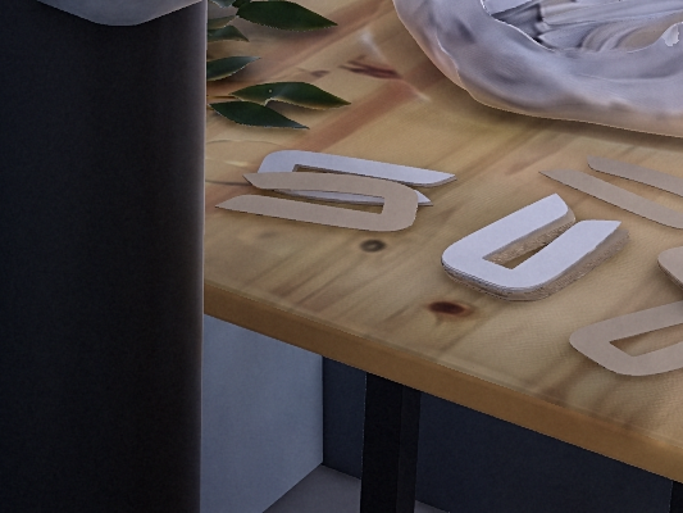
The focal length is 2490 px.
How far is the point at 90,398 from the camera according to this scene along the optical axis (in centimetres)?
121.8

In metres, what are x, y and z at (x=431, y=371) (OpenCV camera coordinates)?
(0.051, 0.065, 1.421)

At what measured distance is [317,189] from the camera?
1601 millimetres

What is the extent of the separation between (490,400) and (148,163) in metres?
0.317

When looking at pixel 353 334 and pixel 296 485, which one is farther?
pixel 296 485

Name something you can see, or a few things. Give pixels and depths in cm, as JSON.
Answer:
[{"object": "green leafy branch", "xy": [251, 112], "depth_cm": 170.8}]

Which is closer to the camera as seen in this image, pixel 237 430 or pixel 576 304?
pixel 576 304

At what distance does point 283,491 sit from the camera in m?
2.590

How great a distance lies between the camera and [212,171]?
1.633 m

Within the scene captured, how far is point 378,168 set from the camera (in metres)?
1.637

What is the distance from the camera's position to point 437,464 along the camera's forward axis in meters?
2.558

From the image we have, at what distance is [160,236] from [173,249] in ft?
0.044

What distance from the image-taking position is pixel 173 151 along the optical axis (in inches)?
46.60

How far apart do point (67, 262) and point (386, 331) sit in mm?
311

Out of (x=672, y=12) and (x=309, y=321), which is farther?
(x=672, y=12)

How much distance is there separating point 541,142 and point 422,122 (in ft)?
0.278

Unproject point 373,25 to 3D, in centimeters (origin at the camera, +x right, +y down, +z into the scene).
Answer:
(2.4, -17.4, 187.2)

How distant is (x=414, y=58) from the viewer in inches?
71.54
